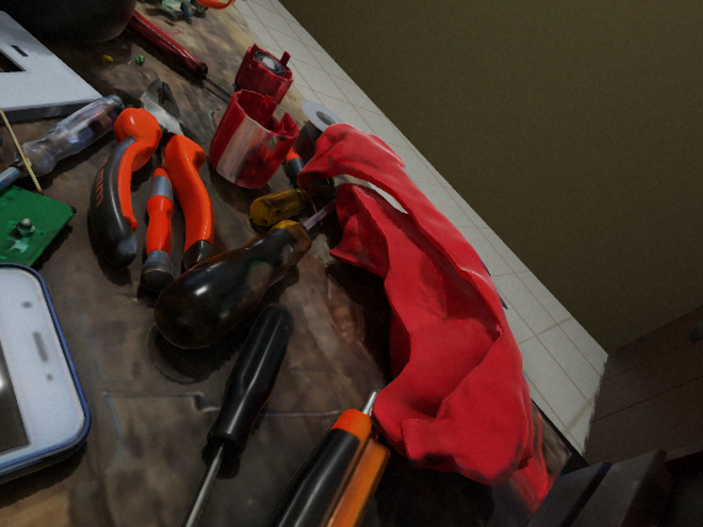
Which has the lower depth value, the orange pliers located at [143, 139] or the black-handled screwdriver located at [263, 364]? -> the black-handled screwdriver
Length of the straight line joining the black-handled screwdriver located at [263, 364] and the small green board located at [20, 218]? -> about 124 millimeters
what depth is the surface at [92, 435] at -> about 132 millimeters
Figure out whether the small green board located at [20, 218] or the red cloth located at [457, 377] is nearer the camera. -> the small green board
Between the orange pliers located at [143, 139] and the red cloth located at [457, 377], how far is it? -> about 225 millimeters
